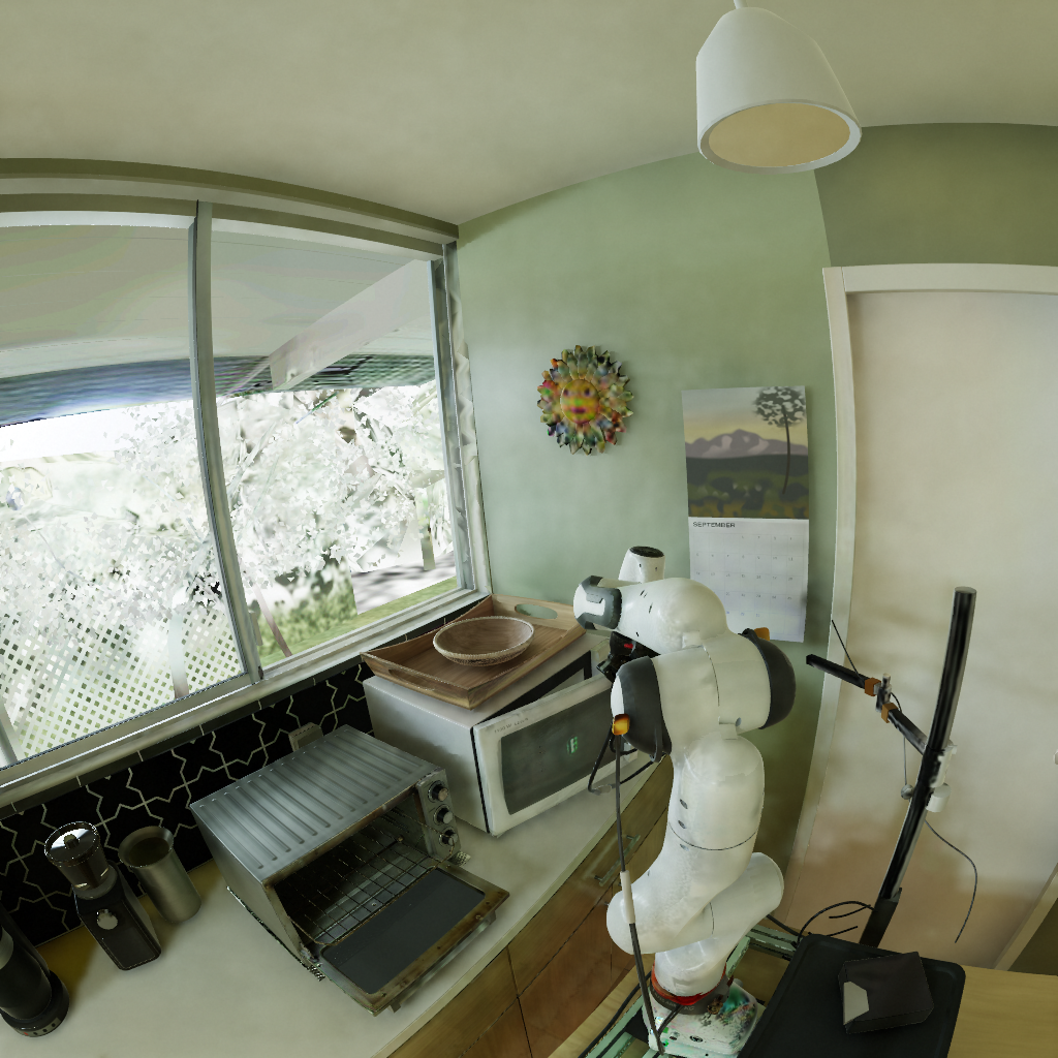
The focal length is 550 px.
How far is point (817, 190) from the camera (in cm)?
94.2
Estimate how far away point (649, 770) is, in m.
1.279
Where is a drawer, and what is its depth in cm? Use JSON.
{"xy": [521, 955], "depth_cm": 84.6}
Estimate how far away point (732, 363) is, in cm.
117.3
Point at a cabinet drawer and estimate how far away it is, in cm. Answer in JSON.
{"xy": [473, 1002], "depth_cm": 72.8}
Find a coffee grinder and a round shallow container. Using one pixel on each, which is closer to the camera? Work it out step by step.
Coffee grinder: pixel (128, 948), depth ≈ 59.3 cm
Round shallow container: pixel (489, 644), depth ≈ 137.3 cm
Compare the depths: 59.3 < 137.3
Answer: coffee grinder
